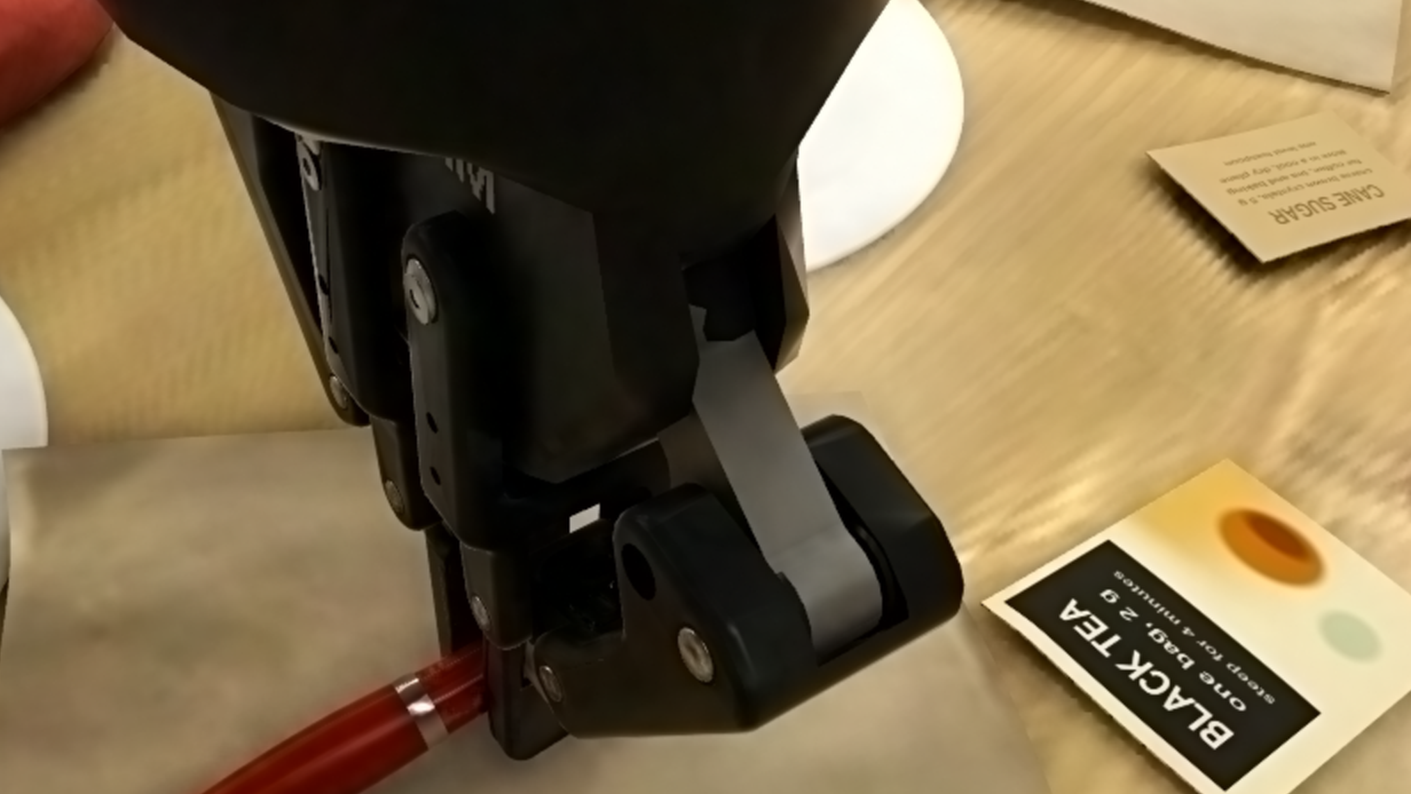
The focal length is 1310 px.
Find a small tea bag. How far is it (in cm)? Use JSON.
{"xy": [1305, 626], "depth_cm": 24.0}
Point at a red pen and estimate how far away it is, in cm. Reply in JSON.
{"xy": [283, 793], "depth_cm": 19.6}
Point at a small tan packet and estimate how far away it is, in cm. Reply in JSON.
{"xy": [1312, 164], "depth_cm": 32.7}
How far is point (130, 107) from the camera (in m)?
0.321
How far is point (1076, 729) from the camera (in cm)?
22.9
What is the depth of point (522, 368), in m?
0.133
